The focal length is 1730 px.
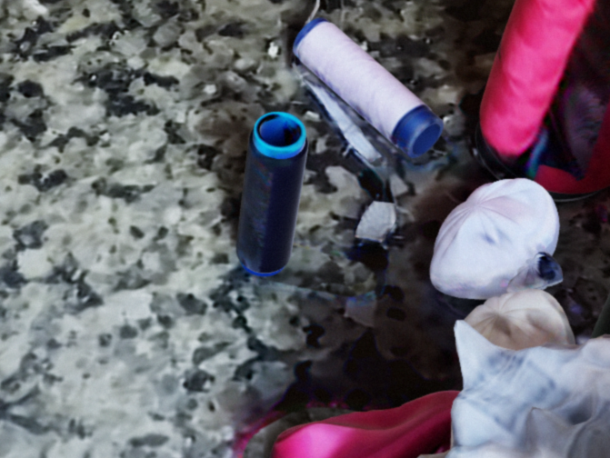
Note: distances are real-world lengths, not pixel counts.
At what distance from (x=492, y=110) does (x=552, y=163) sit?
26 mm

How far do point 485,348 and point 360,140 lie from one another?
0.16m

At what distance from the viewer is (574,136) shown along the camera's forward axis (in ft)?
1.72

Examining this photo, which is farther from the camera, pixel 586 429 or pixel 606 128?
pixel 606 128

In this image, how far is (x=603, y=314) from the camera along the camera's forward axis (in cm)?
48.9

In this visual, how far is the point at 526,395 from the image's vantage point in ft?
1.28

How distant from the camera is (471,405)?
392 millimetres

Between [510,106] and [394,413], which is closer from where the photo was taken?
[394,413]

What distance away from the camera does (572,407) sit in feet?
1.26

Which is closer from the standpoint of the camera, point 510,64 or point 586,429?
point 586,429

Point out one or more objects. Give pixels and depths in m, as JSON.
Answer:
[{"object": "small whitish scrap", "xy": [370, 222], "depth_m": 0.533}, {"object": "pale lilac fabric puff", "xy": [503, 232], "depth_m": 0.502}, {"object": "small lilac thread spool", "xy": [371, 94], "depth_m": 0.550}, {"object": "thin grey strip", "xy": [354, 137], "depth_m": 0.552}, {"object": "small black thread spool", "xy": [275, 184], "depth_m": 0.483}]

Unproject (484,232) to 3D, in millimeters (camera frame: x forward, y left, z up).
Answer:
(503, -52, -1)

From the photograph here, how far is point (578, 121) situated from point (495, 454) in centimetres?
16.7

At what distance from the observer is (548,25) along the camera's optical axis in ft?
1.65

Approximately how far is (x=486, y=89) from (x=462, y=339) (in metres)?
0.17

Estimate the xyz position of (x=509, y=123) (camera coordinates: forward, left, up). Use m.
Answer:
(0.535, -0.063, 0.033)

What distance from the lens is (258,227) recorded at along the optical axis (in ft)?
1.64

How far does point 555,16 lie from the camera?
50.0 cm
